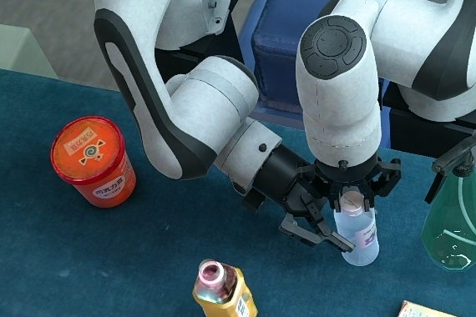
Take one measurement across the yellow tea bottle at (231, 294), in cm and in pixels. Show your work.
Physical span ≈ 6.8 cm
Edge pixels: (202, 309), (247, 287)
Span in the image = √((247 − 202)² + (309 − 287)²) = 50 px
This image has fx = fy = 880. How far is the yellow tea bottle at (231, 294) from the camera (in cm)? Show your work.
Distance from the camera = focal length × physical span ÷ span in the image = 880 × 6.8 ÷ 50 = 119.7 cm
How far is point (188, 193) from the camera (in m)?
1.43
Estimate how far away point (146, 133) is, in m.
1.10
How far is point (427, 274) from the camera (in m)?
1.30
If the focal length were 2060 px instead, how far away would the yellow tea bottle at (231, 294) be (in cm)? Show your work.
Distance from the camera = focal length × physical span ÷ span in the image = 2060 × 6.8 ÷ 50 = 280.2 cm
